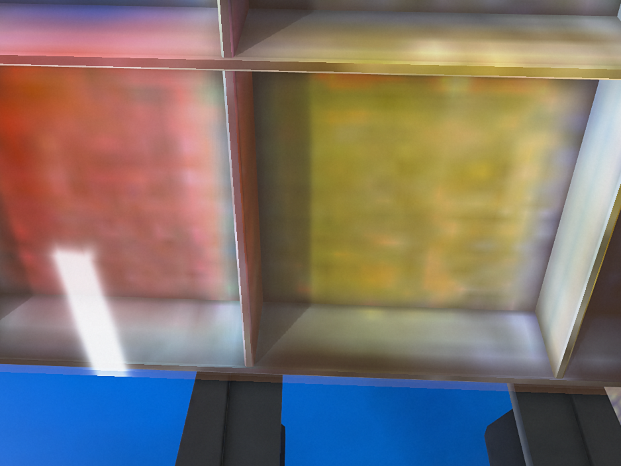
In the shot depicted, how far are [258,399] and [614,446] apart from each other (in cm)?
4.9

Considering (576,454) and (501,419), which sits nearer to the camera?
(576,454)

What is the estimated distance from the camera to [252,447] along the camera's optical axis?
0.316 feet

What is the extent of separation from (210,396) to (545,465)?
46 millimetres

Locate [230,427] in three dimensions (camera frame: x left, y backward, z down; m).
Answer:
(0.011, -0.099, 0.027)

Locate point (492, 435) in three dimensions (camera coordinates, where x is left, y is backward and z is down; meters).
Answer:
(-0.030, -0.117, 0.033)

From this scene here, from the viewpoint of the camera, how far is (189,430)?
3.83 inches

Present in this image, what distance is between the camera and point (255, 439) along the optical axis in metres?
0.10

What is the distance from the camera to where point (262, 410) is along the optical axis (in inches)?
3.96

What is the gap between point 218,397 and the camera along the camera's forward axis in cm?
10.1

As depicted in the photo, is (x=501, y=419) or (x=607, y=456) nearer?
(x=607, y=456)

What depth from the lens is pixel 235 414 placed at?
100mm

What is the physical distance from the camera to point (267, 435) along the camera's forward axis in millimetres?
98

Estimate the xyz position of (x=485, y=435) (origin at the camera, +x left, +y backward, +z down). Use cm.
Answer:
(-2.9, -12.0, 3.4)

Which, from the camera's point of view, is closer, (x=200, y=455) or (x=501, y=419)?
(x=200, y=455)

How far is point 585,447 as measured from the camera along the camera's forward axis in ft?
0.32

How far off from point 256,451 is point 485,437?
0.145 ft

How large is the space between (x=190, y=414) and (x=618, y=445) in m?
0.06

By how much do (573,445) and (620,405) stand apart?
73 millimetres

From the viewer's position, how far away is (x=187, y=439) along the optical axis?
0.10m
